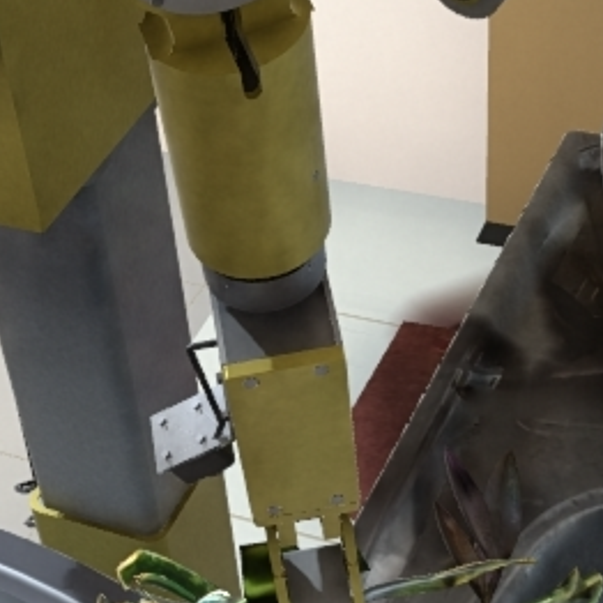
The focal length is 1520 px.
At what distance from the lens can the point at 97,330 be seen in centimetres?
119.7

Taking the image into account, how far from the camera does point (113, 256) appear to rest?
45.91 inches

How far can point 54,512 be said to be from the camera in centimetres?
137.5

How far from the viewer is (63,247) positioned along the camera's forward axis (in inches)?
45.36

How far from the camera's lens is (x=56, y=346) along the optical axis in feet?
4.04

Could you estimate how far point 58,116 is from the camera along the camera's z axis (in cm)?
101.2

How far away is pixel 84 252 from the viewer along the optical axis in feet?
3.76

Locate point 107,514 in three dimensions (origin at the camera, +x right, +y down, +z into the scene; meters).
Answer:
(-0.175, 0.191, 1.352)

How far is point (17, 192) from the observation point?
100.6 cm

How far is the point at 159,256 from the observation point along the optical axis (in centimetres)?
124.4
